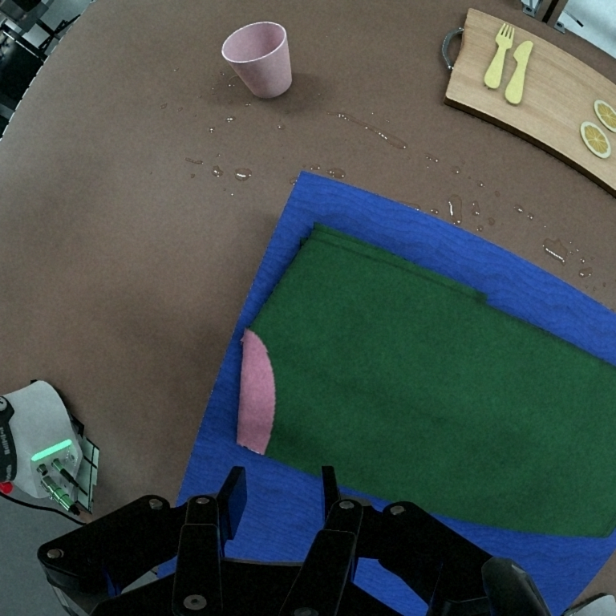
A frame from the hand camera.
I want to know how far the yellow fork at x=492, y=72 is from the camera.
approx. 28.3 centimetres
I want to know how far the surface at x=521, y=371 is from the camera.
approx. 18.8 centimetres
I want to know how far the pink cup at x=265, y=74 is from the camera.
approx. 29.4 centimetres
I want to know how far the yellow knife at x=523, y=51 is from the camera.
approx. 27.6 centimetres
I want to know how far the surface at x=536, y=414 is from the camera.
approx. 18.5 centimetres
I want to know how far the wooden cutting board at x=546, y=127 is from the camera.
approx. 27.6 centimetres
